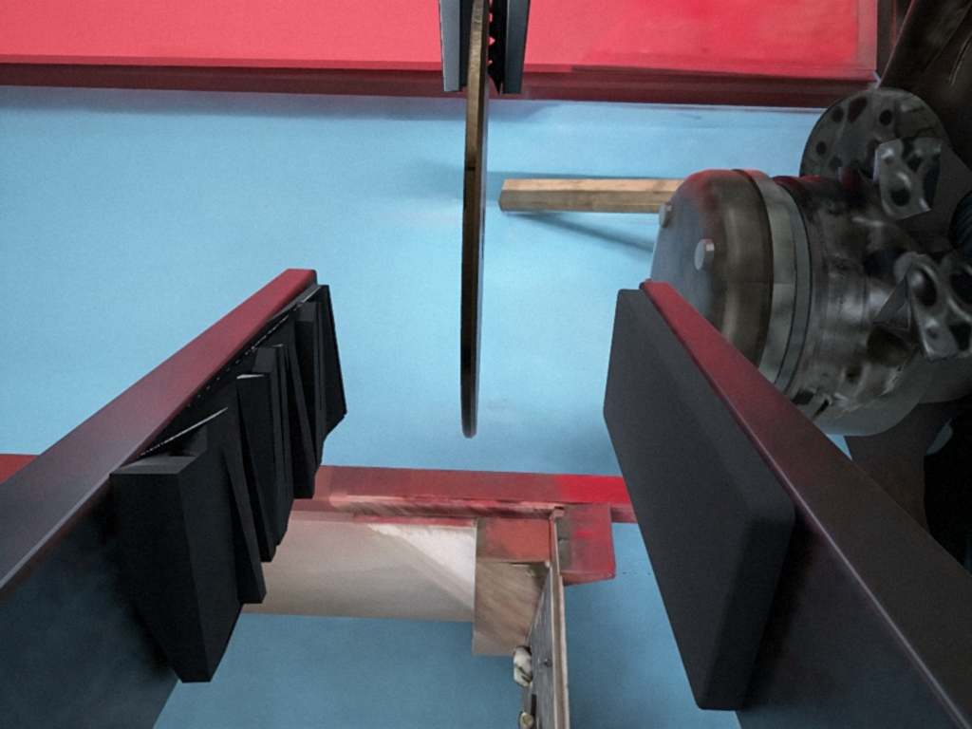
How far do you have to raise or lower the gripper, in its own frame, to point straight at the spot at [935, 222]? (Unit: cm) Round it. down: 2 centimetres
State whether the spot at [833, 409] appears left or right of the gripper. right
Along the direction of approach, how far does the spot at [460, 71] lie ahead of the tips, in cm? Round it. approximately 7 centimetres
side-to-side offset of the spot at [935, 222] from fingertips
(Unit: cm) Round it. right: 18 centimetres
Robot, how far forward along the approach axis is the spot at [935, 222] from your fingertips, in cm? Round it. approximately 17 centimetres
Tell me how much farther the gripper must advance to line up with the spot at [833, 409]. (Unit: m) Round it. approximately 0.16 metres
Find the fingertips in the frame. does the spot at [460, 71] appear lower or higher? higher
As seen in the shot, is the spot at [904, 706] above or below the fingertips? below
